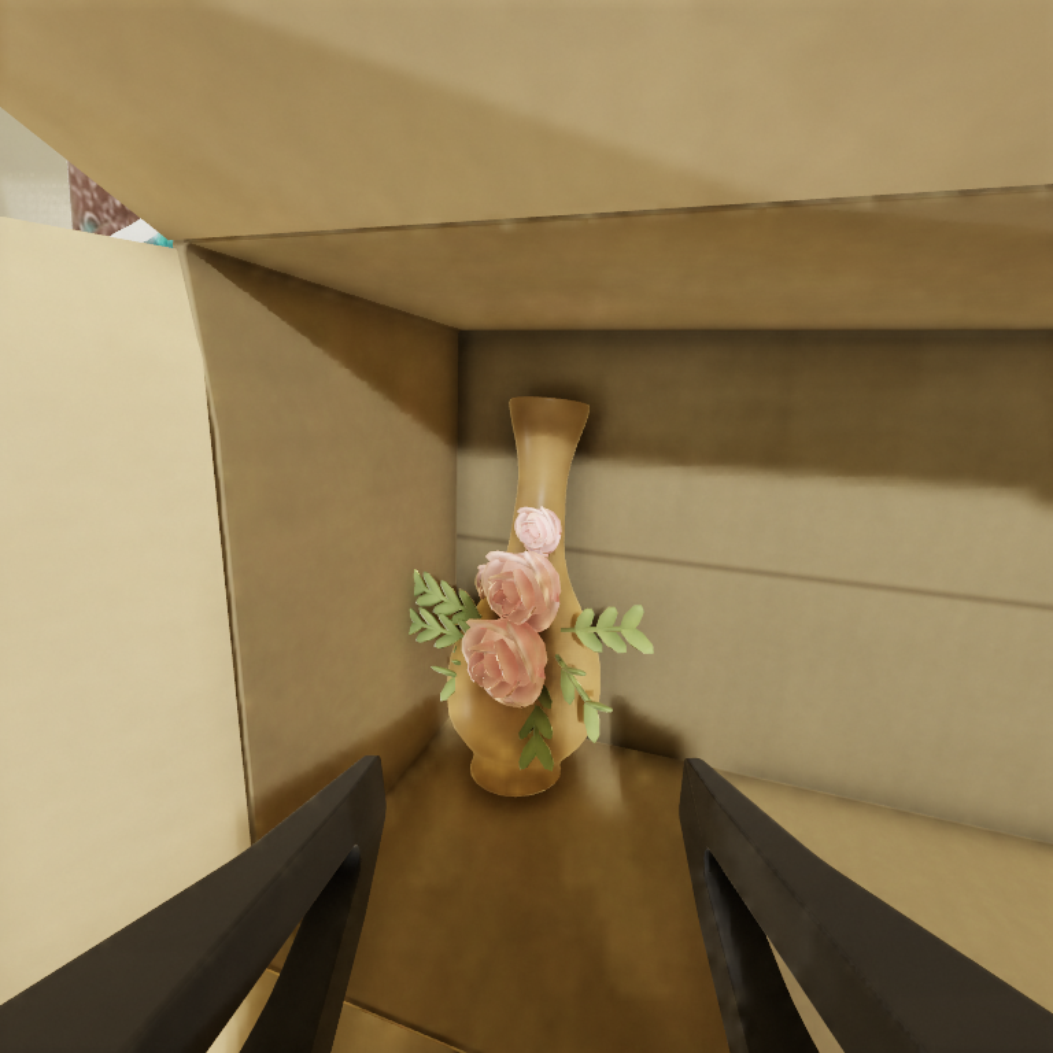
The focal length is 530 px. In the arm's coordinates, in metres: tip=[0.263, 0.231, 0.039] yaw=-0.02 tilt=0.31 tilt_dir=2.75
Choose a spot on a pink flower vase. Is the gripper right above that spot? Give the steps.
Pink flower vase: pixel (524, 609)
Going straight down, the gripper lands at: (575, 684)
Gap right in the image ≈ -0.014 m
Gap up in the image ≈ 0.018 m
Image right, in the arm's axes = (cos(yaw), sin(yaw)) = (cos(-0.02), sin(-0.02)) = (1.000, -0.020)
Image up, in the arm's axes = (-sin(yaw), cos(yaw)) = (0.020, 1.000)
Move = gap right × image right + gap up × image up = -0.014 × (1.000, -0.020) + 0.018 × (0.020, 1.000) = (-0.014, 0.018) m
New position = tip + move = (0.263, 0.231) + (-0.014, 0.018) = (0.249, 0.249) m
Length of the move = √((-0.014)² + 0.018²) = 0.023 m
Lined up (within 0.02 m)? 0.023 ≥ 0.02, so no
